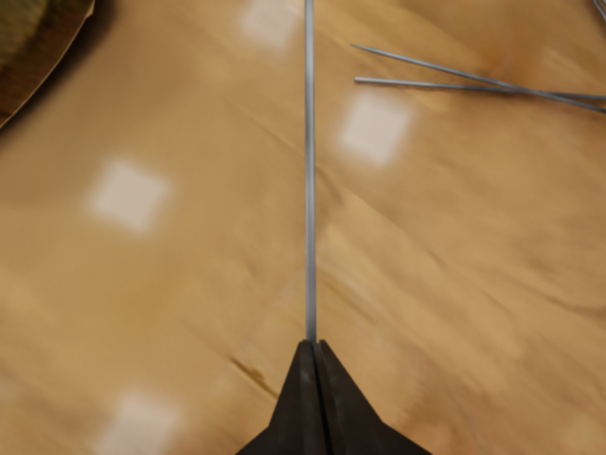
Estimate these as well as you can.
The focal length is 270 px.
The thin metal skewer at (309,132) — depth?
approx. 7.1 cm

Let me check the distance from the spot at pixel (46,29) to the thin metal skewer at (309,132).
approx. 15.1 cm

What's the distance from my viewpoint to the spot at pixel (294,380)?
approx. 4.9 cm

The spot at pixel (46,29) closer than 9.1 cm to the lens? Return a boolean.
false

